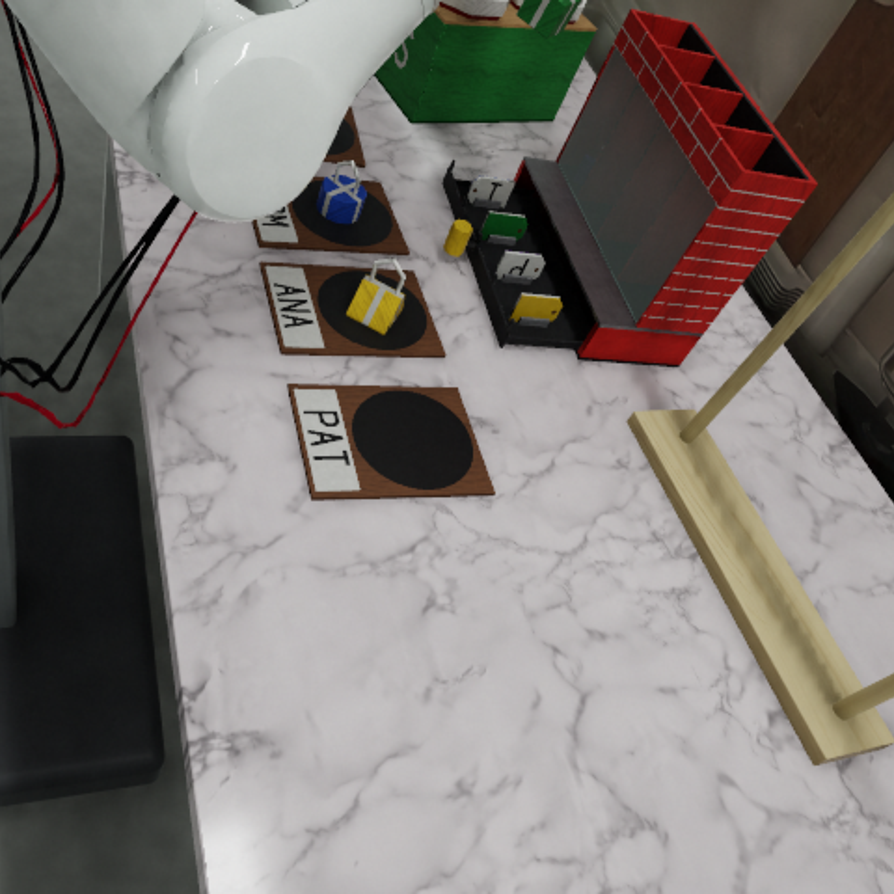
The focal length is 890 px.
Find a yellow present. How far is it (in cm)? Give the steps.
Pixel: (379, 300)
Endpoints: (366, 325), (398, 262)
Apparent size = √((398 − 366)² + (325 − 262)²) = 71 px
True size ≈ 6.5 cm
Distance from the camera = focal length × true size / apparent size = 890 × 6.5 / 71 = 81.5 cm
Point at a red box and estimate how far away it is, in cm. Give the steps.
Pixel: (641, 203)
Endpoints: (493, 325), (755, 102)
Apparent size = √((755 − 493)² + (325 − 102)²) = 344 px
True size ≈ 31.2 cm
Distance from the camera = focal length × true size / apparent size = 890 × 31.2 / 344 = 80.7 cm
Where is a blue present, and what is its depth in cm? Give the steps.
Pixel: (349, 200)
Endpoints: (333, 221), (353, 161)
Apparent size = √((353 − 333)² + (221 − 161)²) = 63 px
True size ≈ 6.1 cm
Distance from the camera = focal length × true size / apparent size = 890 × 6.1 / 63 = 86.2 cm
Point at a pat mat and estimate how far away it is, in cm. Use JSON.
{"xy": [434, 451], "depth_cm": 73.6}
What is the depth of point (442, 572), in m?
0.667
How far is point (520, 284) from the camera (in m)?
0.912
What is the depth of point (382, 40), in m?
0.479
